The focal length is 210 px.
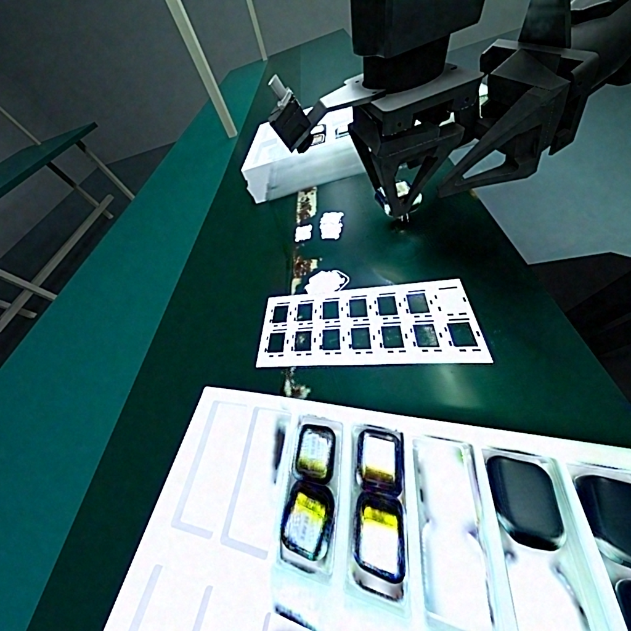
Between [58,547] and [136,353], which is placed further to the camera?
[136,353]

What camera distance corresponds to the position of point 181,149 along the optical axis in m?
0.883

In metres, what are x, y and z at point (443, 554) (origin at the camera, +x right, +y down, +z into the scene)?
(0.101, 0.187, 0.162)

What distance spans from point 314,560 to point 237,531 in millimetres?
80

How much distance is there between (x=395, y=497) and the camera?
0.175 metres

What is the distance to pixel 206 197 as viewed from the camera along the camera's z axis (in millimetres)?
594

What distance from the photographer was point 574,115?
161mm

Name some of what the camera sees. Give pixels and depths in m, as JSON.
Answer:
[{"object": "white sheet", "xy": [452, 299], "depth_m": 0.271}, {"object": "open black casing", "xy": [387, 476], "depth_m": 0.182}]

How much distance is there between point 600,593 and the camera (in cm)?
13.2

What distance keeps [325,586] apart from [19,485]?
420 millimetres

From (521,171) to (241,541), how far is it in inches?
16.81

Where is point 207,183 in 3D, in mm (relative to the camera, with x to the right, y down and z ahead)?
(-334, -411, 642)

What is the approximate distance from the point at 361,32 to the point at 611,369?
38.55 inches

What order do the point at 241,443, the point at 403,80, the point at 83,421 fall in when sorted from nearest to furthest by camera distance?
the point at 403,80 → the point at 241,443 → the point at 83,421

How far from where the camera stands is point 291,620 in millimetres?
154

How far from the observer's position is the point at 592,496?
152 millimetres

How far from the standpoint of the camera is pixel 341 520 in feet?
0.574

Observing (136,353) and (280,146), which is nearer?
(136,353)
